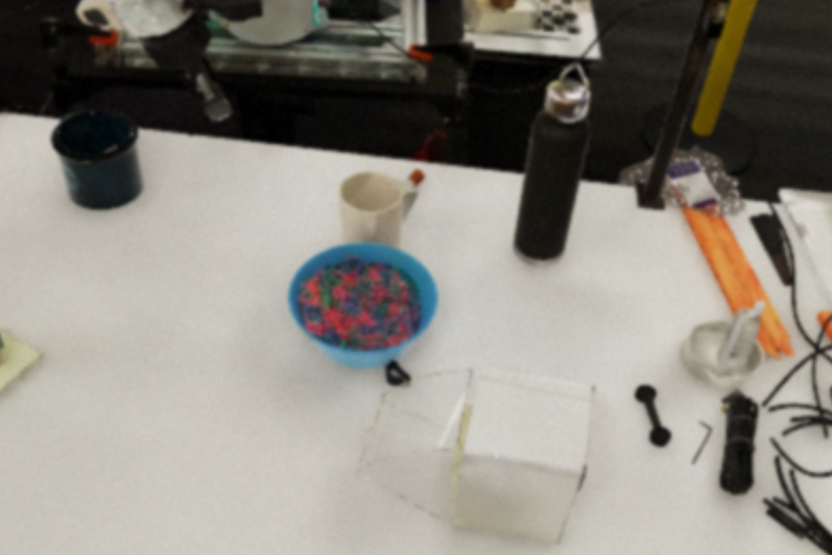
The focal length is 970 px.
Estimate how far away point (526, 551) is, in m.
1.018
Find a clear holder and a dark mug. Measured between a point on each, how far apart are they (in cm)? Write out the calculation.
Clear holder: pixel (521, 452), depth ≈ 94.0 cm
Dark mug: pixel (81, 159), depth ≈ 122.0 cm
Gap across the image ≈ 63.5 cm
Depth gap = 122.0 − 94.0 = 28.0 cm
Total distance = √(gap across the image² + depth gap²) = √(63.5² + 28.0²) = 69.4 cm
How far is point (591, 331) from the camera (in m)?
1.247
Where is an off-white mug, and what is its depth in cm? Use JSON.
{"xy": [375, 217], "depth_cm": 120.8}
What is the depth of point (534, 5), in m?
1.717
